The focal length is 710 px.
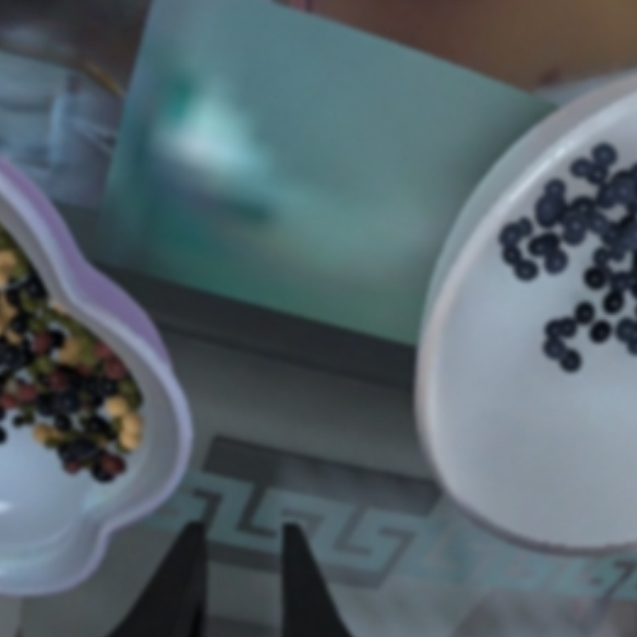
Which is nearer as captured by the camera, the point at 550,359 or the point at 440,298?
the point at 440,298

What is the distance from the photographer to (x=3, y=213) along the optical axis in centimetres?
13.9

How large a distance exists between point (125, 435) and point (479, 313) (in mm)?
95

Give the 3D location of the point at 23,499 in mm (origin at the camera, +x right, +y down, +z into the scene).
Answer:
(-97, 62, 218)

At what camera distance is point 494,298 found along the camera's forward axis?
0.174 m

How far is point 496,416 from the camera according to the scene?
177mm

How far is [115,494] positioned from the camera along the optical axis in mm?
185

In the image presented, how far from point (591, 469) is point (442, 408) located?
0.057 meters

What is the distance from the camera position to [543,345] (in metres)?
0.184

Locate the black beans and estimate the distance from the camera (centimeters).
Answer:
[616, 189], 15.2 centimeters

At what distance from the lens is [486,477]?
0.542ft

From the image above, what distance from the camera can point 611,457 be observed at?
0.182 metres

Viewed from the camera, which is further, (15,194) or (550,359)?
(550,359)

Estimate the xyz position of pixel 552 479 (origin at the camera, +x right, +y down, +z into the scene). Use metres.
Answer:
(0.061, 0.043, 0.177)

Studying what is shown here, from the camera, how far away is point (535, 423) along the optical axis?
0.601 feet

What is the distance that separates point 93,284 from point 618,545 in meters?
0.147
